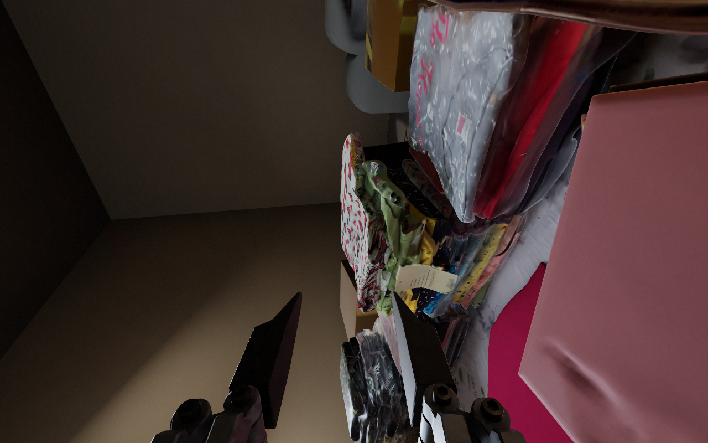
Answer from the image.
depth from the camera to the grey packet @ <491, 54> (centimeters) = 30.2
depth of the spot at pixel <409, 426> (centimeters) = 96.4
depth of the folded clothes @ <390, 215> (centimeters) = 47.0
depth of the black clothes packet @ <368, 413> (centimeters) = 85.6
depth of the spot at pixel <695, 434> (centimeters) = 14.7
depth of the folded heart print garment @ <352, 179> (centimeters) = 60.9
